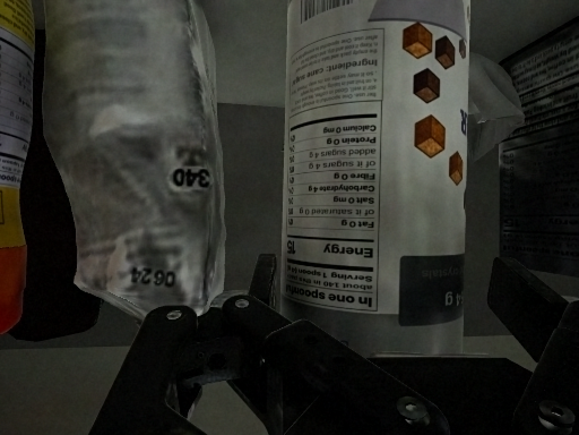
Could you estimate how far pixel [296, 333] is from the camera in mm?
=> 92
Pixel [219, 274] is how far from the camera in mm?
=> 211
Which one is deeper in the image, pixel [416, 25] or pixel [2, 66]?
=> pixel [2, 66]
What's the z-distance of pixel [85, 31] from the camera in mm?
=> 167
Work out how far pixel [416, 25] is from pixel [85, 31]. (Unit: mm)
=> 138
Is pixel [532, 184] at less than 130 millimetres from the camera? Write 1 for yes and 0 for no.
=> 0
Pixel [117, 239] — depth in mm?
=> 167
